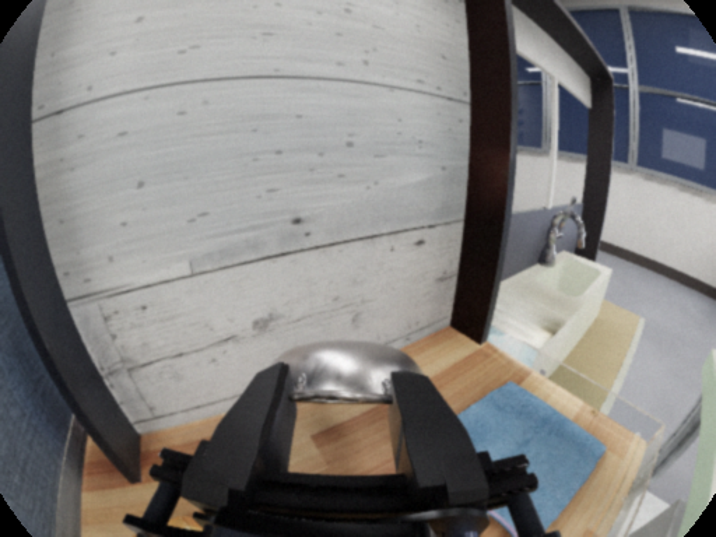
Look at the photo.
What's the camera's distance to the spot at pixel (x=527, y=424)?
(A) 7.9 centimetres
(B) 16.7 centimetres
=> (B)
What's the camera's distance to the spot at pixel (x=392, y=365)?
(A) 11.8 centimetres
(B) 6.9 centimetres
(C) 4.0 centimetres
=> (A)
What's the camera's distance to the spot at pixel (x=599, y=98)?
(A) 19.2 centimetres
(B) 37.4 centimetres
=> (B)
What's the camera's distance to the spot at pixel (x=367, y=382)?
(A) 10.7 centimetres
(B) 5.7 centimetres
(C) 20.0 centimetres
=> (A)
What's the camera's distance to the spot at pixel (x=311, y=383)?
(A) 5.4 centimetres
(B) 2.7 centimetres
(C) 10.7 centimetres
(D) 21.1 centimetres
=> (C)
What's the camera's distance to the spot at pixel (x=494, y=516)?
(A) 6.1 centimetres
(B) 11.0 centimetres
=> (B)
